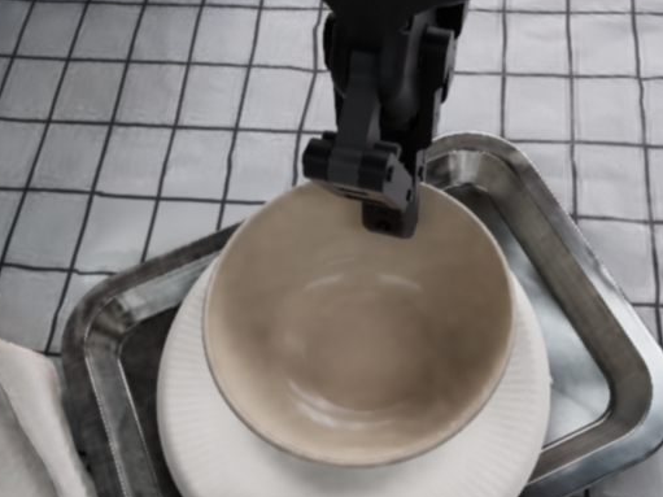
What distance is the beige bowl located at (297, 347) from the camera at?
327 millimeters.
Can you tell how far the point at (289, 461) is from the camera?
343 millimeters.
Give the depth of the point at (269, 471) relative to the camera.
342 millimeters.
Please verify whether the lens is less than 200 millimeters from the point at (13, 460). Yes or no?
No.
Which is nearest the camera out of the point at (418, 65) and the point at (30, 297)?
The point at (418, 65).
